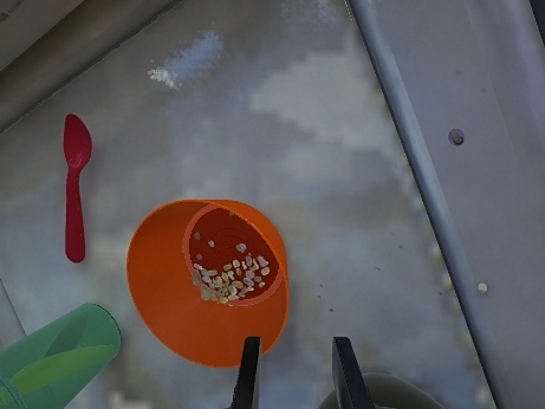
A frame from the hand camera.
State the lateral offset of the oats at (x=237, y=284) with respect to the gripper tips. Reply in plain English. -> 47mm to the left to line up with the oats at (x=237, y=284).
How much left-right adjustment before the fingers are lined up with the green plastic cup at (x=57, y=374)? Tell me briefly. -> From here, 194mm to the left.
Ignoring left-right and up-down, how far ahead of the fingers along the gripper's axis is the red spoon at (x=73, y=129)? Tell me briefly. -> Around 131mm to go.
The orange bowl at (x=172, y=229) — left of the gripper or not? Yes or no? -> yes
Quick one: gripper-relative move to the spot at (x=311, y=407), all three components? Answer in a sentence. -> It's 18mm to the right, 140mm down and 78mm forward.
Horizontally speaking, is the red spoon at (x=73, y=129) right of the tool tip? Yes or no? -> no
how far ahead of the gripper tips is the green plastic cup at (x=57, y=374) along its axis
Tell me briefly. -> The green plastic cup at (x=57, y=374): 70mm.
How far does the hand need to go straight ahead to be even with the orange bowl at (x=172, y=229)? Tell me briefly. -> About 88mm along the axis.
